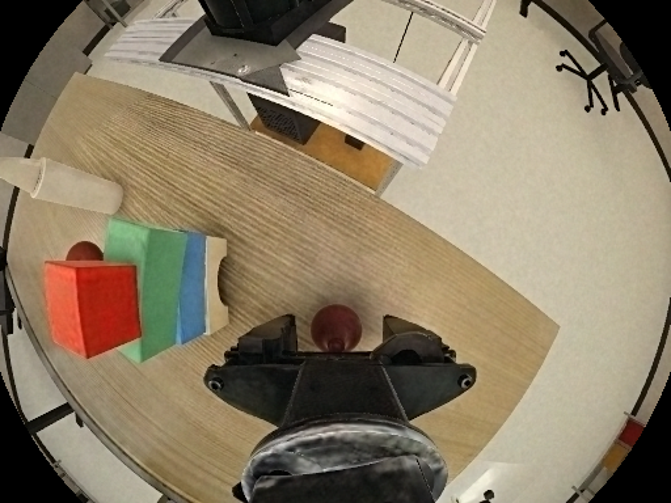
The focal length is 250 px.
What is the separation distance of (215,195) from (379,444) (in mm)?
175

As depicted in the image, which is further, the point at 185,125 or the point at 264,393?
the point at 185,125

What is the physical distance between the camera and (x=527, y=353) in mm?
156

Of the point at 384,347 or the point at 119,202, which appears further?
the point at 119,202

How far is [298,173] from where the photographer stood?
16.0cm

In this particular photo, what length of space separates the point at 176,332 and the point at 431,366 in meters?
0.115

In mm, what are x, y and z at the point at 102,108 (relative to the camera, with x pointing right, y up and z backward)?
(-283, 175, -164)

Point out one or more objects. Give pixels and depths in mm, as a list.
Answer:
- red cube (105,311): 53 mm
- cream block (214,244): 140 mm
- pale cylinder (100,194): 132 mm
- blue rectangular block (188,330): 108 mm
- green rectangular block (157,291): 83 mm

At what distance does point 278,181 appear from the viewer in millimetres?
160

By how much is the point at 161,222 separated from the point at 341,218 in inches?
5.55

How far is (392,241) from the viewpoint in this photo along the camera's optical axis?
0.521ft

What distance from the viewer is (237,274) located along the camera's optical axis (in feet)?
0.519

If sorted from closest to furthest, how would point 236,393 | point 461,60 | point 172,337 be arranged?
point 236,393 → point 172,337 → point 461,60

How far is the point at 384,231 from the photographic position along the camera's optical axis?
6.26 inches

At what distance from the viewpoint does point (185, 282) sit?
107 millimetres

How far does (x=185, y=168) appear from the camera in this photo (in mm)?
161

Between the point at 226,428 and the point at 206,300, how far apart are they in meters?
0.124

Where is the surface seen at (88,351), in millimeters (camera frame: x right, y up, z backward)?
(-75, -31, -43)
